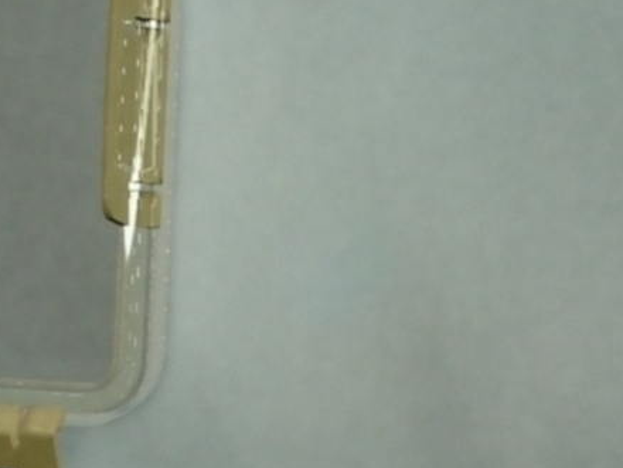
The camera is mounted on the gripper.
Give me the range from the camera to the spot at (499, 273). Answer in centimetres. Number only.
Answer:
22.1
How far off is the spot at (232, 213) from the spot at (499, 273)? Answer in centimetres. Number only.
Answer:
7.8
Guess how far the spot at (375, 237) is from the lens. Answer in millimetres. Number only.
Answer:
222
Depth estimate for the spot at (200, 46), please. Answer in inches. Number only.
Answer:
8.8
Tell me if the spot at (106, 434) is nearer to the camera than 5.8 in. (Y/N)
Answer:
N
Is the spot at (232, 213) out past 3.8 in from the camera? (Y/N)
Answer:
Y
